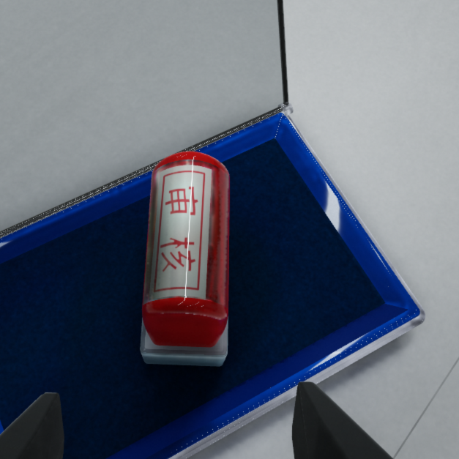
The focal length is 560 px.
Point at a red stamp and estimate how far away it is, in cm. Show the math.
Location: (198, 273)
Endpoints: (145, 256), (229, 259)
Size in pixels = √((229 − 145)² + (259 − 256)²) = 84 px
Real size ≈ 1.9 cm
Distance = focal length × real size ÷ size in pixels = 560 × 1.9 ÷ 84 = 12.7 cm
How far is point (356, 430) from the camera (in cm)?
8.7
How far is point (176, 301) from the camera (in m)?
0.12
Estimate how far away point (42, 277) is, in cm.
17.6
